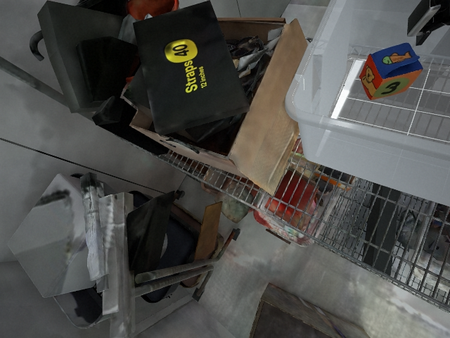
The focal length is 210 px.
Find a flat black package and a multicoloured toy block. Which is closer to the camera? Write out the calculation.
Flat black package: at (187, 44), depth: about 39.7 cm
Multicoloured toy block: at (375, 79), depth: about 46.6 cm
Depths: 39.7 < 46.6
Closer to the camera: flat black package
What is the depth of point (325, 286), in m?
1.023
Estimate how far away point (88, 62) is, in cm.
44.4
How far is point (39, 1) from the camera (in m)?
0.528
